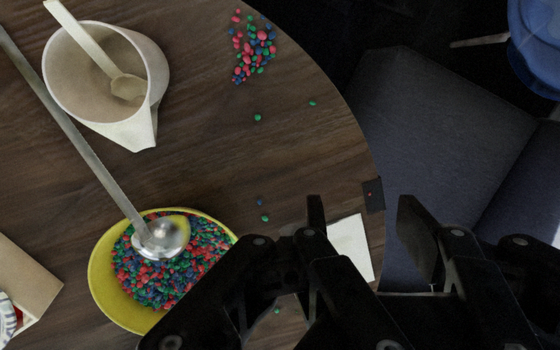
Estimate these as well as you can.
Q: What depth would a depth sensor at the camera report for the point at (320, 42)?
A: 136.8 centimetres
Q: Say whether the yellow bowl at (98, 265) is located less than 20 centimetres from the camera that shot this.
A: no
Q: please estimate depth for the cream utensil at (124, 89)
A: 34.4 centimetres
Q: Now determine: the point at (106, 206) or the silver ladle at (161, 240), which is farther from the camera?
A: the point at (106, 206)
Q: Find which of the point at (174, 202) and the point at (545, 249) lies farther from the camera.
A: the point at (174, 202)
